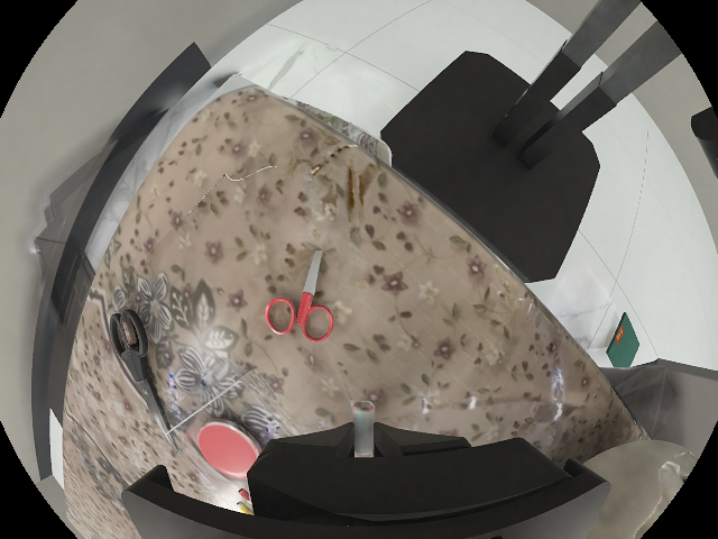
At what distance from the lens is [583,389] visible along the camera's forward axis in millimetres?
136

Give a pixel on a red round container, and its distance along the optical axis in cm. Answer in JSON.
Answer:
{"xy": [219, 436], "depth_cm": 13.0}

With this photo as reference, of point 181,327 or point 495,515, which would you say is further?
point 181,327

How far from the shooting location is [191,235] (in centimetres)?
14.5

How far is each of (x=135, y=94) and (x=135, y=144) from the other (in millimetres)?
251

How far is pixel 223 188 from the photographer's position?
5.78 inches

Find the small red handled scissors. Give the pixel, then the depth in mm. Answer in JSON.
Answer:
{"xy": [309, 283], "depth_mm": 139}

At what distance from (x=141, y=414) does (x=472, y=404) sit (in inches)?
9.47

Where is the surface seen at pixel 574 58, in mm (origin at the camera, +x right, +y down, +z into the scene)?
(379, -369, 253)

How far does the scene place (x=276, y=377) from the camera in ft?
0.460

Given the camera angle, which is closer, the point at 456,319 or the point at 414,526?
the point at 414,526

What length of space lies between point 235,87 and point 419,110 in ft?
1.984

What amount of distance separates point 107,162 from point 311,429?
1.379 metres

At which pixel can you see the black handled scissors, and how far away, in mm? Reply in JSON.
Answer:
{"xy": [140, 374], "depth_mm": 132}

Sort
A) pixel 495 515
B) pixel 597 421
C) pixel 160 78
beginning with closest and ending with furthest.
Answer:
pixel 495 515 < pixel 597 421 < pixel 160 78

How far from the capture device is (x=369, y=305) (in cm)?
14.2

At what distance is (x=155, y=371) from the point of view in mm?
141

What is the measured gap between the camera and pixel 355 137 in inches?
10.74

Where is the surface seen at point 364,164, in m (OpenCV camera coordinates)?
(0.003, -0.060, 0.146)

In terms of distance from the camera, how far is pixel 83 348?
14.2 centimetres
